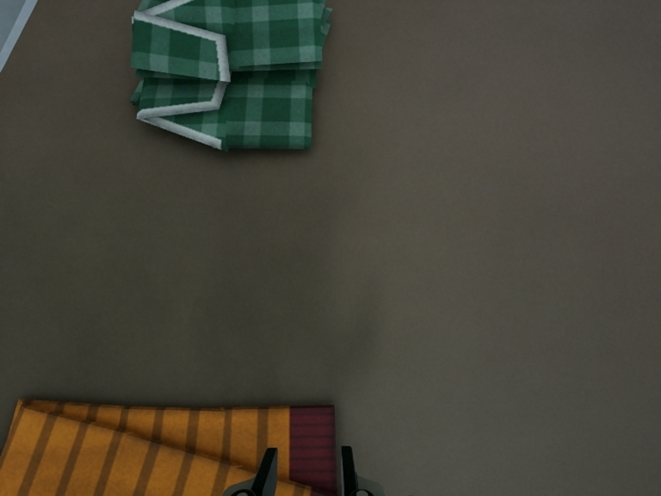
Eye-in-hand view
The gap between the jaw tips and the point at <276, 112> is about 0.271 m.
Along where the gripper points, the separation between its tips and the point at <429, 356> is 0.042 m.
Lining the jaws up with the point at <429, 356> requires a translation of 0.087 m to the right and 0.049 m up.
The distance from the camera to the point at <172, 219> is 0.248 m.
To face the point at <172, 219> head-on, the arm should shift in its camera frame up.
